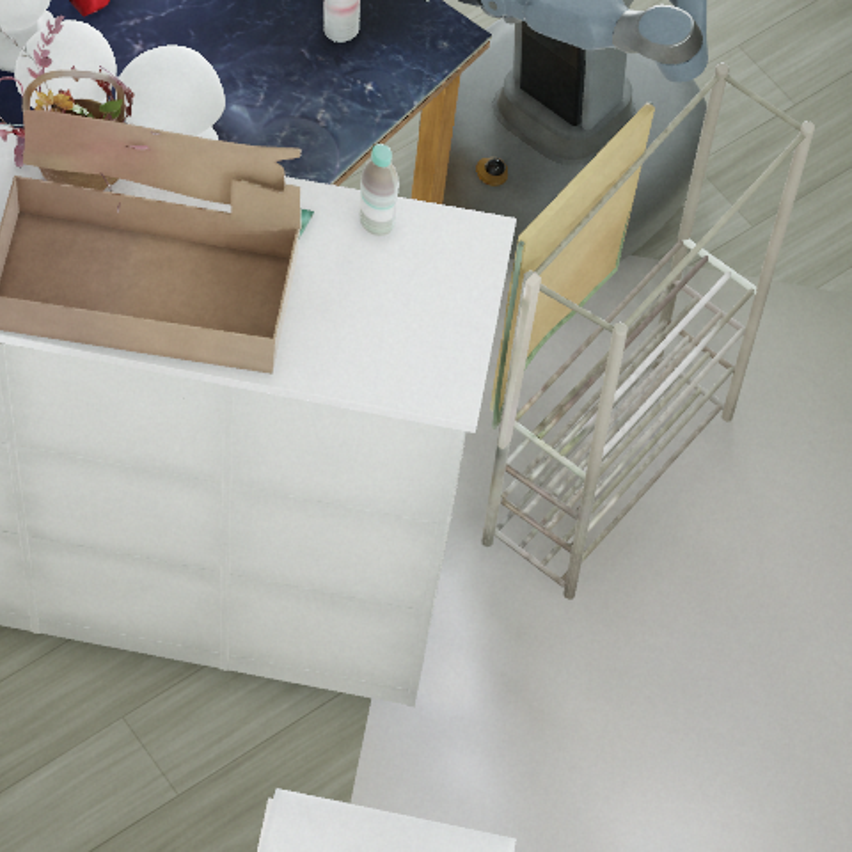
the cardboard box at column 245, row 272_width - 0.49 m
the water bottle at column 371, row 205 to the cardboard box at column 245, row 272 straight line - 0.24 m
